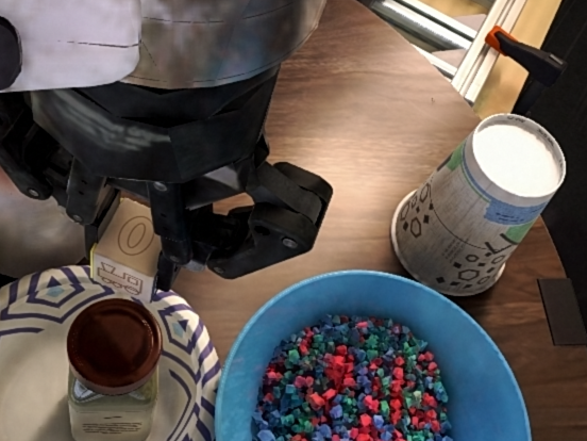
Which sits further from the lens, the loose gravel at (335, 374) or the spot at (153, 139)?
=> The loose gravel at (335, 374).
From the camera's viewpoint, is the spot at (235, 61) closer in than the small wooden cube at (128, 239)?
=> Yes.
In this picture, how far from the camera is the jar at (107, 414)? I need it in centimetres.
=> About 39.6 centimeters.
